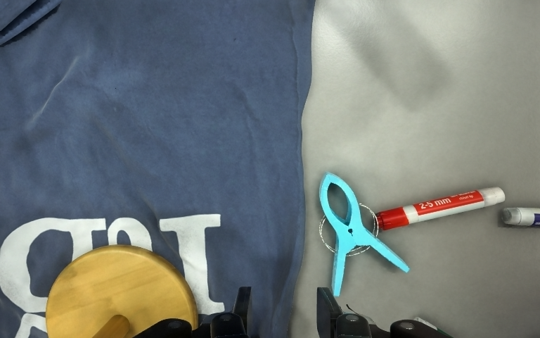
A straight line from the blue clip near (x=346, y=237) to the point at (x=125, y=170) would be 0.236 meters long.
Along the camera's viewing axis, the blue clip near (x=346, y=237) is 0.311 meters out.
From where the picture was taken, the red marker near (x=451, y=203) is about 0.308 meters away.
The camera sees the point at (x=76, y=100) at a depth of 0.328 meters.
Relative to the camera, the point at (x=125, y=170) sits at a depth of 0.336 meters.
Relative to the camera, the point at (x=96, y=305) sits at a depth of 0.339 meters.
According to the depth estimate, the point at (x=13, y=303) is 0.354 meters from the camera.
